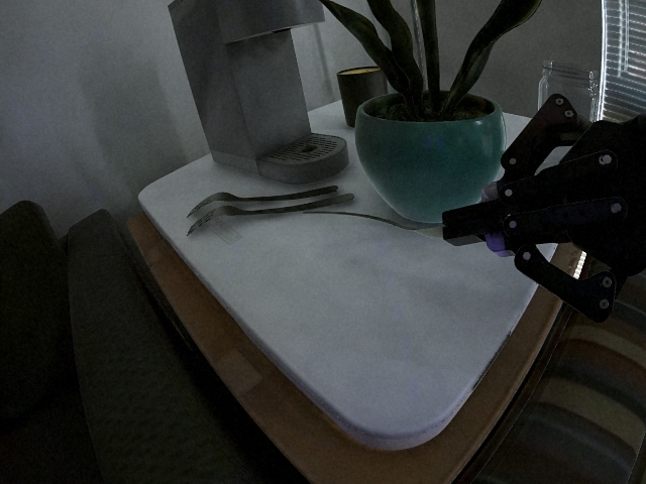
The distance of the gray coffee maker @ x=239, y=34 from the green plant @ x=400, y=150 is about 240 millimetres.
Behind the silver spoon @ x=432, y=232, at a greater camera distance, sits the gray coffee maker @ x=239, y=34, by 120 millimetres.
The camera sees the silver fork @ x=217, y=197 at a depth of 388 millimetres.
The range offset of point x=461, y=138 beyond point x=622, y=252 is 112 millimetres.
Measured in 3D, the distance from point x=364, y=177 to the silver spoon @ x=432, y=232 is 217 millimetres.
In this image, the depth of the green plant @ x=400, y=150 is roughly 240 millimetres.
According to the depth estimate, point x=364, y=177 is 400 millimetres from the camera.
